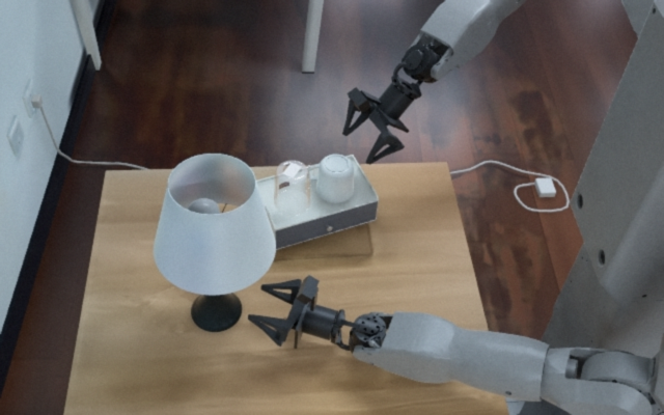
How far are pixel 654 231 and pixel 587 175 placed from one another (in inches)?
6.67

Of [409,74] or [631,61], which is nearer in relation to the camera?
[631,61]

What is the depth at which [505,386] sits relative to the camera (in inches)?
48.57

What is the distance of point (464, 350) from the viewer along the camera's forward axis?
1265 millimetres

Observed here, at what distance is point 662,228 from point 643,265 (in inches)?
3.51

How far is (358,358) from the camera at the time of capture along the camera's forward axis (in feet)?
4.440

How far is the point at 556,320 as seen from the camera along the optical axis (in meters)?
1.561

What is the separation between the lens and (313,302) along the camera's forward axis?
52.33 inches

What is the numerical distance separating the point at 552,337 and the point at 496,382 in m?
0.400

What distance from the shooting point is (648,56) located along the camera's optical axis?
1.030 m

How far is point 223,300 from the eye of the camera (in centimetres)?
142.3

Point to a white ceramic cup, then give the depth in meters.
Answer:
(331, 183), 1.532 meters

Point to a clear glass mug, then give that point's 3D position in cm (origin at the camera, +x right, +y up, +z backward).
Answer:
(297, 180), at (-6.9, 5.4, -148.1)

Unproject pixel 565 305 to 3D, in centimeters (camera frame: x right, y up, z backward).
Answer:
(47.1, -19.7, -150.8)

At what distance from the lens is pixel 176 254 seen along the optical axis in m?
1.227

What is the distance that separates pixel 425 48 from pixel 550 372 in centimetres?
63.4

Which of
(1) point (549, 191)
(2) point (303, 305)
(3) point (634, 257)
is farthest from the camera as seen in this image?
(1) point (549, 191)

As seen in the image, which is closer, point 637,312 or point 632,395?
point 632,395

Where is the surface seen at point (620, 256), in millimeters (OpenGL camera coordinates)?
(443, -76, -1149)
